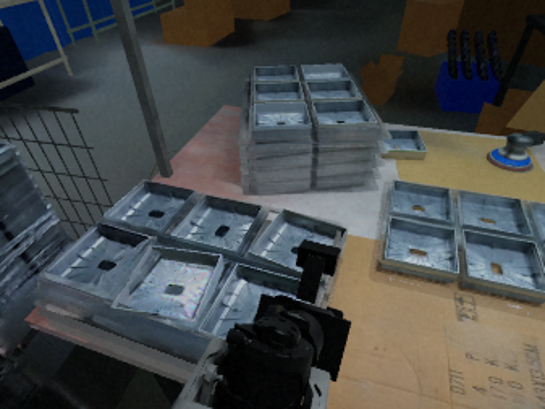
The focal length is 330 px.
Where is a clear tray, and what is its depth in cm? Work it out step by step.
Location: (346, 164)
Opposite edges: (241, 165), (383, 160)
Span in the image = sqrt((383 - 241)^2 + (165 - 160)^2) = 142 px
Physical span ≈ 35.2 cm
Distance = focal length * physical span / span in the image = 330 * 35.2 / 142 = 81.8 cm
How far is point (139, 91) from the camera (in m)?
0.77
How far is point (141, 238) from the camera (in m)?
0.61
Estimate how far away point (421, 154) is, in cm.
94.6
